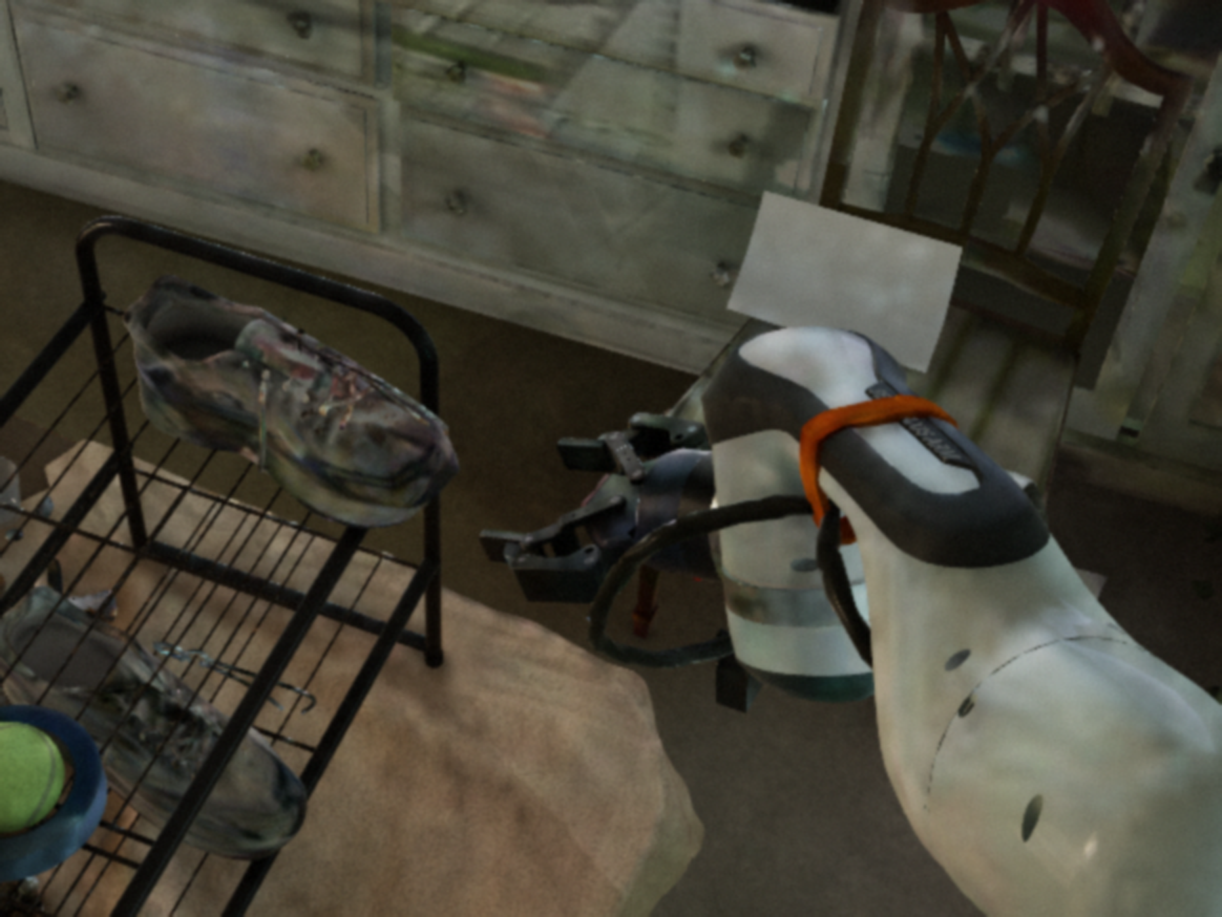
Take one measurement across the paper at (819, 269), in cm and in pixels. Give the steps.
True size ≈ 28.6 cm
Edge pixels: (748, 246), (946, 311)
Size in the image = √((946 - 748)² + (311 - 246)²) = 208 px
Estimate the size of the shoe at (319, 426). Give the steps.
True size ≈ 24.9 cm
Edge pixels: (122, 319), (438, 490)
Size in the image = √((438 - 122)² + (490 - 319)²) = 359 px
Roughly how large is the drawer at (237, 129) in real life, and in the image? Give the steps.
True size ≈ 63.7 cm
Edge pixels: (23, 74), (379, 166)
Size in the image = √((379 - 23)² + (166 - 74)²) = 368 px
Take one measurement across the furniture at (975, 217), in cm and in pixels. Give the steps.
True size ≈ 40.2 cm
Edge pixels: (826, 164), (1115, 267)
Size in the image = √((1115 - 826)² + (267 - 164)²) = 307 px
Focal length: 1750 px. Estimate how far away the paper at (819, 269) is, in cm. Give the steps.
Distance from the camera = focal length · true size / size in the image = 1750 · 28.6 / 208 = 240.6 cm
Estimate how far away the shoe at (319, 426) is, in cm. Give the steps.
Distance from the camera = focal length · true size / size in the image = 1750 · 24.9 / 359 = 121.4 cm
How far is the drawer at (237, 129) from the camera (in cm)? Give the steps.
Distance from the camera = focal length · true size / size in the image = 1750 · 63.7 / 368 = 302.9 cm
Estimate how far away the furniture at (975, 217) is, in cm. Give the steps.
Distance from the camera = focal length · true size / size in the image = 1750 · 40.2 / 307 = 229.2 cm
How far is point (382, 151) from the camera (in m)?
2.820
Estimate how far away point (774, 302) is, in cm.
235.2
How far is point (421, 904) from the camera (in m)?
1.375
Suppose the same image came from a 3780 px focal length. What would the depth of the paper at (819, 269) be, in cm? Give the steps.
Distance from the camera = focal length · true size / size in the image = 3780 · 28.6 / 208 = 519.8 cm
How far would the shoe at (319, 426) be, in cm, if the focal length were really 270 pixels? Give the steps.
Distance from the camera = focal length · true size / size in the image = 270 · 24.9 / 359 = 18.7 cm
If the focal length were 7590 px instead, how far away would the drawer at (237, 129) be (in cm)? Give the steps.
Distance from the camera = focal length · true size / size in the image = 7590 · 63.7 / 368 = 1313.8 cm
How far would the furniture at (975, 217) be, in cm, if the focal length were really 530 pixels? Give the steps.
Distance from the camera = focal length · true size / size in the image = 530 · 40.2 / 307 = 69.4 cm
